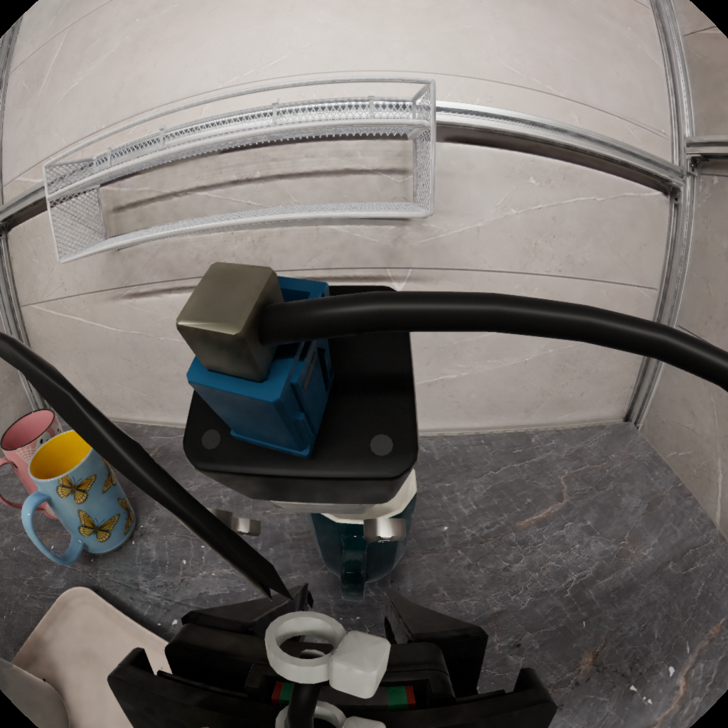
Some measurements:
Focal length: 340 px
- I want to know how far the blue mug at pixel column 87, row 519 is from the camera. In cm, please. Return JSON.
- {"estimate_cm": 22.4}
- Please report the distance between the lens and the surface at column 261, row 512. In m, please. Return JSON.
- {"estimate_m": 0.334}
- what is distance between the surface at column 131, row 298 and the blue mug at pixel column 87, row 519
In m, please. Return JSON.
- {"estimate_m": 0.329}
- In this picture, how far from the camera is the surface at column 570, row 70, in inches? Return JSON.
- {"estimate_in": 10.4}
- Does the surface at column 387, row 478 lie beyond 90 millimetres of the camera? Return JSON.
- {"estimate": false}
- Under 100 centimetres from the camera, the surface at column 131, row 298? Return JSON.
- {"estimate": true}
